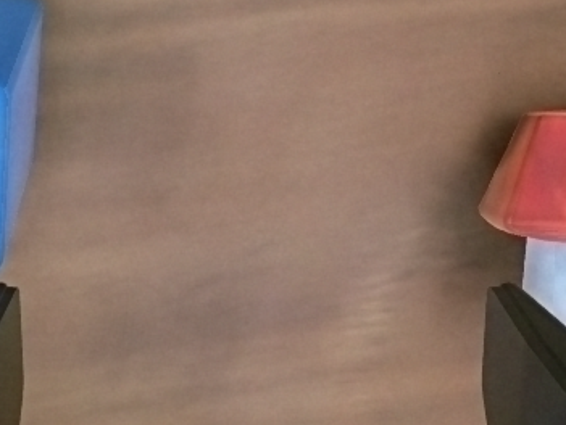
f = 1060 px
Q: What is the true 3D distance from the surface at (x=221, y=2) to the surface at (x=10, y=253)? Answer in mm.
A: 55
Q: Which sits further from the lens, the surface at (x=221, y=2) or the surface at (x=384, y=243)?
A: surface at (x=384, y=243)
Q: The surface at (x=524, y=356) is how far from the camera? Answer in mm.
A: 96
Q: What's the camera depth reading for the surface at (x=10, y=253)? Answer in mm.
A: 172
Q: Let me know the depth of the surface at (x=439, y=390). Answer in mm.
A: 193
Q: Depth estimate for the surface at (x=531, y=134), please. Answer in mm.
A: 151
Q: What is the depth value of the surface at (x=318, y=37)? Answer in mm.
A: 155
